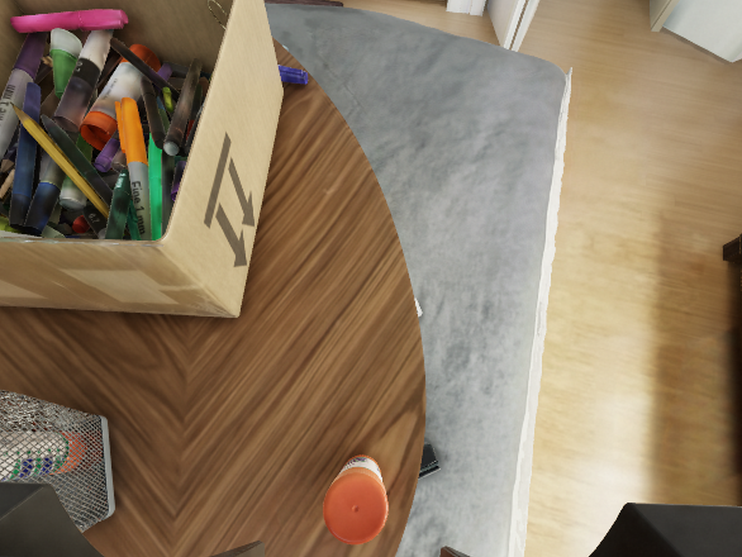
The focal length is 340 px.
Operator: Would lining up on the orange marker at (128, 117) mean heading right? Write 1 for yes and 0 for no.
Robot: 0
Operator: Quick one: in the hand's frame, is the spot at pixel (66, 348) up or down from the tool line, and how far in millimetres? Digits only. Positive means up.
Robot: 38
Operator: Ignoring left-right and up-down, how far ahead of the fingers along the gripper's axis is the marker at (75, 110) in millimetres? Digits only.
Robot: 180
Operator: What's the horizontal offset of the marker at (75, 110) from the tool tip in this view in millimetres? Digits only. Count left as positive.
Robot: 205
Operator: What planar move lines the claw up with the spot at pixel (267, 67), no forward motion in millimetres? Digits only. Use signs: + is left and up.
Robot: [77, 249]
